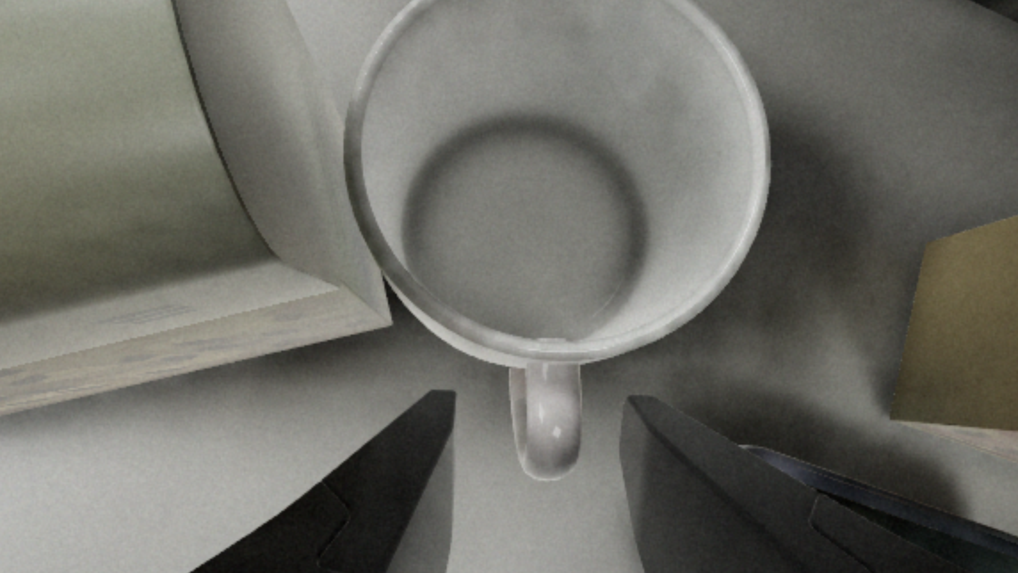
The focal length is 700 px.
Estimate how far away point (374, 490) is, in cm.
6.9
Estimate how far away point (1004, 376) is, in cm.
12.0
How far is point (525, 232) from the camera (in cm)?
15.0
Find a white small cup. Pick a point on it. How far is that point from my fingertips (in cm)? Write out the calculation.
Where the fingertips would meet: pixel (538, 426), depth ≈ 10.6 cm
White small cup: pixel (490, 139), depth ≈ 15.3 cm
Forward = object depth - fingertip depth = 15.3 - 10.6 = 4.7 cm
Right of the fingertips ≈ -0.7 cm
Down from the fingertips ≈ -5.2 cm
Straight-line distance = sqrt(forward^2 + right^2 + down^2) = sqrt(4.7^2 + (-0.7)^2 + (-5.2)^2) = 7.0 cm
